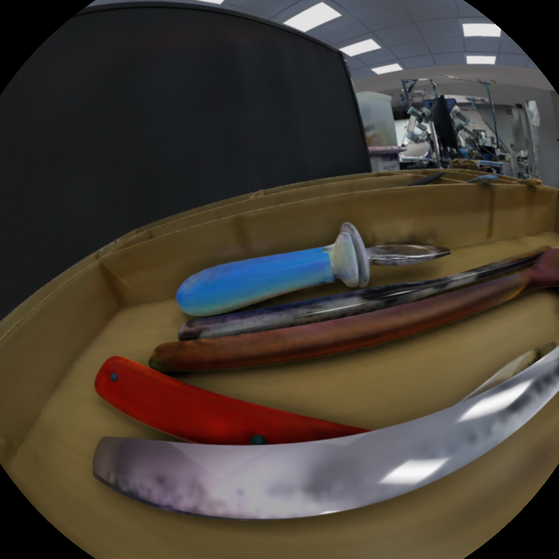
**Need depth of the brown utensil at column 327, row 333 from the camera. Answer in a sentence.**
The brown utensil at column 327, row 333 has a depth from the camera of 0.064 metres.

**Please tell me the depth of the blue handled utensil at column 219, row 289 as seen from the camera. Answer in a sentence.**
The depth at the blue handled utensil at column 219, row 289 is 0.089 metres.

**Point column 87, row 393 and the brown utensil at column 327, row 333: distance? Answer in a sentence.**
The actual distance between point column 87, row 393 and the brown utensil at column 327, row 333 is close to 0.100 metres.

